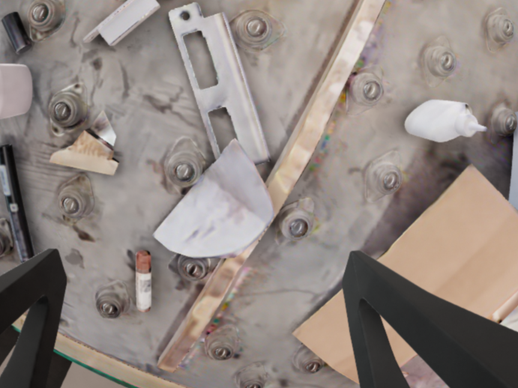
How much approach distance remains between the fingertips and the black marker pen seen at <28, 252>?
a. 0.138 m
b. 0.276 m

a.

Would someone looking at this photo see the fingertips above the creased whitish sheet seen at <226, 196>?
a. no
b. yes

a.

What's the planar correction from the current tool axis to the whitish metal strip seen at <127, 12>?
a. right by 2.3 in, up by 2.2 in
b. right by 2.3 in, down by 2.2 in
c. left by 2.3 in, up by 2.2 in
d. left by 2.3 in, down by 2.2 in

c.

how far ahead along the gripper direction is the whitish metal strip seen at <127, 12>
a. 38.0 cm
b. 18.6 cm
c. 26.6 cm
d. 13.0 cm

b.

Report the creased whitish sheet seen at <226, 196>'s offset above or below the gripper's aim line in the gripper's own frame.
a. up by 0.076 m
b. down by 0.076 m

b.

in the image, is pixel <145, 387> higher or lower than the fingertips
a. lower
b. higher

a.

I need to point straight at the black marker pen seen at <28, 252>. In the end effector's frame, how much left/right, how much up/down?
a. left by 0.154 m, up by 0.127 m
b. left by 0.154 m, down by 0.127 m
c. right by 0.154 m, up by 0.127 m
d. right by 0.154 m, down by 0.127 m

b.

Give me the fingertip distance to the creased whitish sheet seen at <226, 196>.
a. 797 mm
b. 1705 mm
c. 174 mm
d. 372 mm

c.

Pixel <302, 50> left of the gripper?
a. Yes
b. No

b.

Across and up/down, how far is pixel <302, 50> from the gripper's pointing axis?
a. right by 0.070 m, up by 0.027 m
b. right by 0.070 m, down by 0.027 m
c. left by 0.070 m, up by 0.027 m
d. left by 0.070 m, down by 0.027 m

a.

